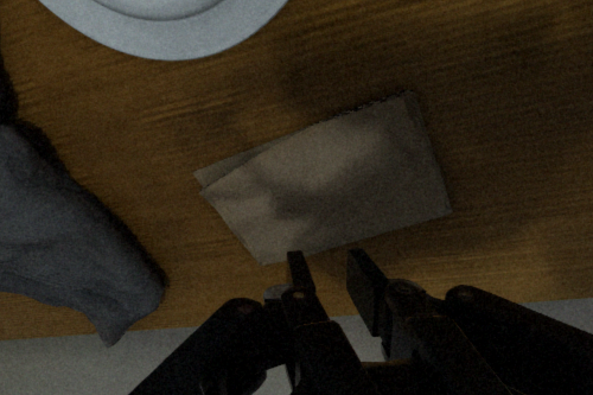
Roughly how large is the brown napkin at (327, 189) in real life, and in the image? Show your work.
Real size ≈ 16.0 cm
Endpoints: (229, 227), (431, 149)
Size in pixels = √((431 − 229)² + (227 − 149)²) = 217 px
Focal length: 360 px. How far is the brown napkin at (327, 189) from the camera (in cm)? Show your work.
Distance from the camera = focal length × real size / size in pixels = 360 × 16.0 / 217 = 26.5 cm
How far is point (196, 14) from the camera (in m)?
0.202
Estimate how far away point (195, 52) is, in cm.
21.7
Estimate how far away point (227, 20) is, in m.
0.203
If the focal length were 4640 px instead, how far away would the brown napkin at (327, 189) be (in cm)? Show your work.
Distance from the camera = focal length × real size / size in pixels = 4640 × 16.0 / 217 = 342.1 cm
